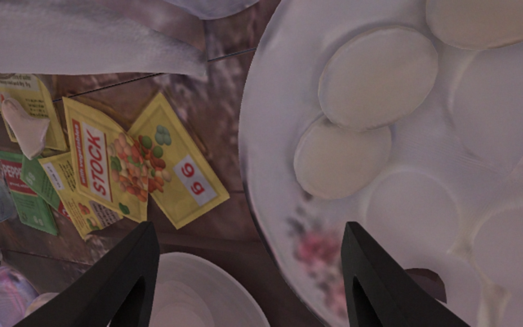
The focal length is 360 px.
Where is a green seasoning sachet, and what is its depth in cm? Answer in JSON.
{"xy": [26, 199], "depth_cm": 38.1}
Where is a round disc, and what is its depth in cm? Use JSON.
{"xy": [373, 86], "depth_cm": 14.2}
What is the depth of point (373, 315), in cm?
9.4
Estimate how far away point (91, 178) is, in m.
0.297
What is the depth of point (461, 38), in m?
0.131
